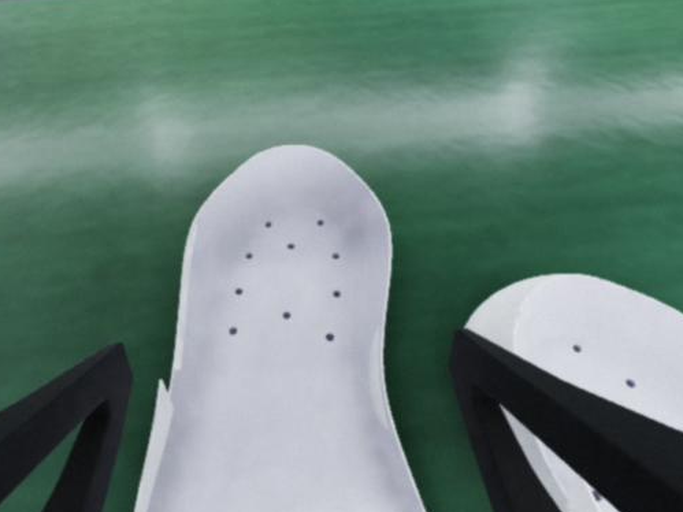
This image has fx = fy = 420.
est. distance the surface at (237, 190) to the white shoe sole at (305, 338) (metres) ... 0.07
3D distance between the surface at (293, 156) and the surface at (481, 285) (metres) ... 0.10
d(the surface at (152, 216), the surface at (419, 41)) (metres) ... 0.23
